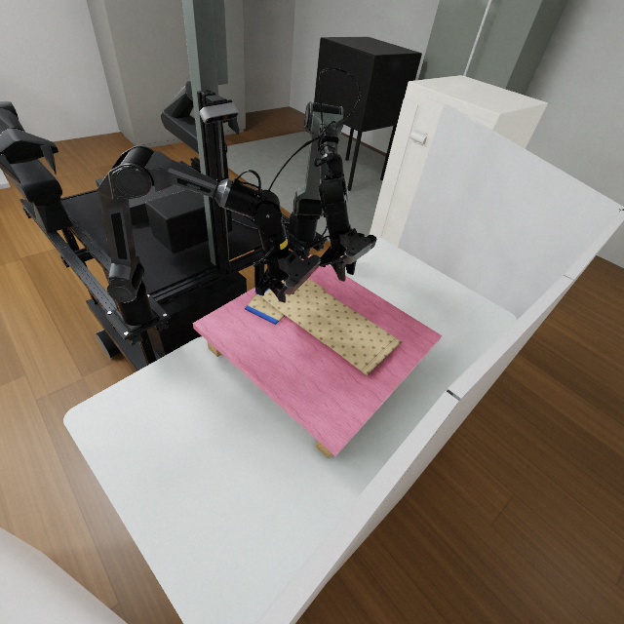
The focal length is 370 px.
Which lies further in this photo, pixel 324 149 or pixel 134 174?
pixel 324 149

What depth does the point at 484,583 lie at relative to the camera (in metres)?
1.304

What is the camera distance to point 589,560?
1394 millimetres

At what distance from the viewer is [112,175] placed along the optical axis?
65.1 centimetres

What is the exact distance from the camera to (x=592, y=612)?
1277mm

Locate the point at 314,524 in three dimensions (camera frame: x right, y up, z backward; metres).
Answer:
(0.005, -0.413, -0.714)

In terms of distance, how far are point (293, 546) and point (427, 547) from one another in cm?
93.6

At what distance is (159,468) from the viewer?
2.481ft

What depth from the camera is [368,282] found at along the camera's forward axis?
1.260 metres

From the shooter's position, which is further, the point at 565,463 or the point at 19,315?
the point at 19,315

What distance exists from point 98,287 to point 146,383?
35.0 cm

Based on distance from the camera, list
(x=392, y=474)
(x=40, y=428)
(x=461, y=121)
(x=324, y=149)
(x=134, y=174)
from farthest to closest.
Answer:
(x=40, y=428) > (x=461, y=121) > (x=324, y=149) > (x=134, y=174) > (x=392, y=474)

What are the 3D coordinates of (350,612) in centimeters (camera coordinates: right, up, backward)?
(12.7, -99.1, -120.7)

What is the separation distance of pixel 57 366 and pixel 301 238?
137.4cm

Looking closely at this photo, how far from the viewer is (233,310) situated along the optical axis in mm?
961

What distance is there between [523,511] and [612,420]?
31.56 inches

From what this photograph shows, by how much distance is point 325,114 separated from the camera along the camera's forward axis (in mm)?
933

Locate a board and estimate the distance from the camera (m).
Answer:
(319, 404), 0.790 m
